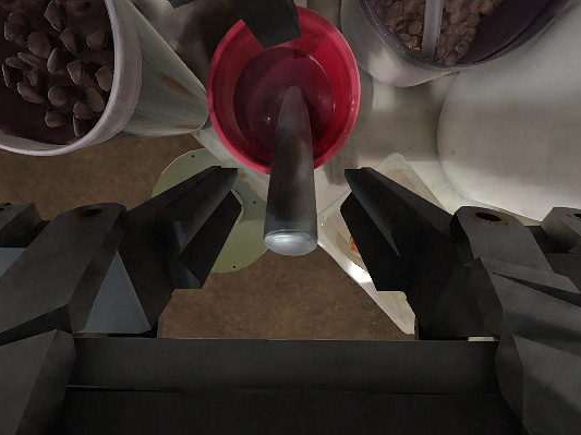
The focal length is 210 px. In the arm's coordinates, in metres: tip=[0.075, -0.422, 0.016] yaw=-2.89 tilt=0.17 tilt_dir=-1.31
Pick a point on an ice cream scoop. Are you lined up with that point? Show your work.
Ice cream scoop: pixel (289, 177)
Spot straight below the gripper: (291, 185)
Error right in the image: about -0.001 m
Error up in the image: about 0.004 m
Image right, in the arm's axes = (cos(yaw), sin(yaw)) = (cos(-2.89), sin(-2.89)) = (-0.969, -0.249)
Image up, in the arm's axes = (-sin(yaw), cos(yaw)) = (0.249, -0.969)
Move = error right * image right + error up * image up = -0.001 * (-0.969, -0.249) + 0.004 * (0.249, -0.969) = (0.002, -0.004) m
New position = tip + move = (0.075, -0.422) + (0.002, -0.004) = (0.077, -0.426) m
Length of the move = sqrt(0.002^2 + (-0.004)^2) = 0.004 m
Lined up (within 0.02 m)? 0.004 < 0.02, so yes
